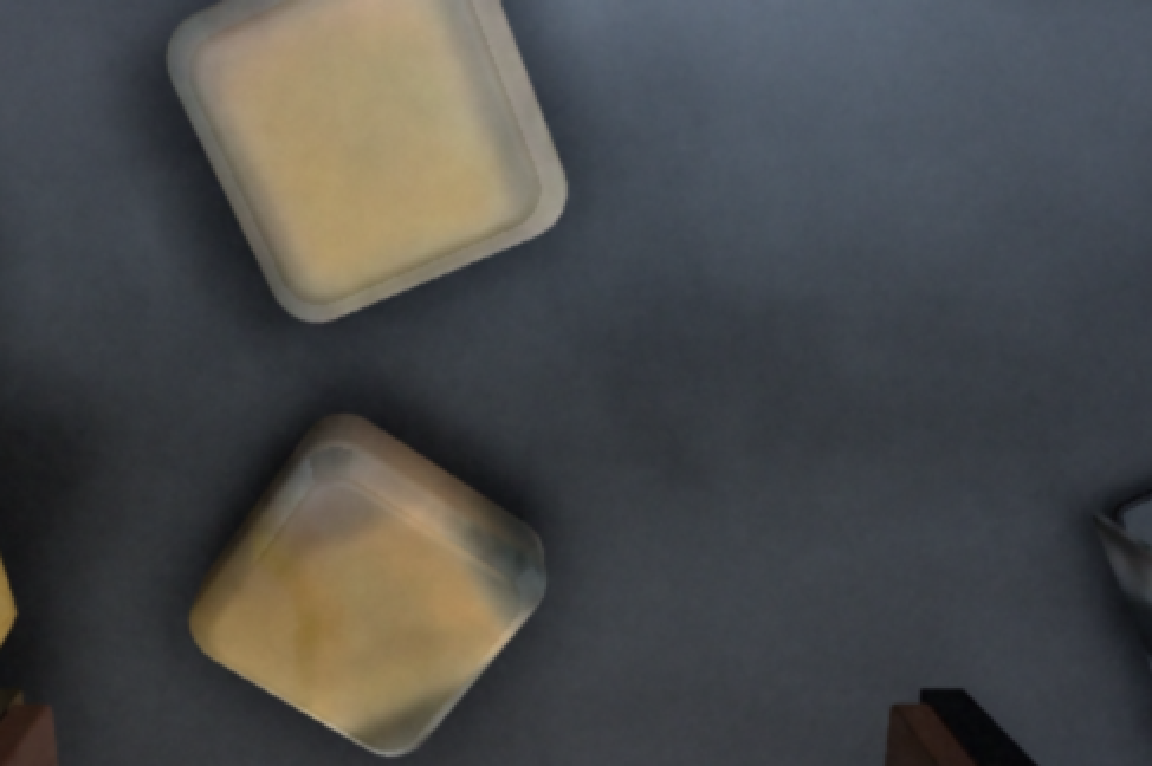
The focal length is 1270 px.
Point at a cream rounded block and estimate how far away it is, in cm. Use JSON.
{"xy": [426, 140], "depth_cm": 12.7}
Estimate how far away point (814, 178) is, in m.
0.143
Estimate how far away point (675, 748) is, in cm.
17.2
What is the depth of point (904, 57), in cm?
13.8
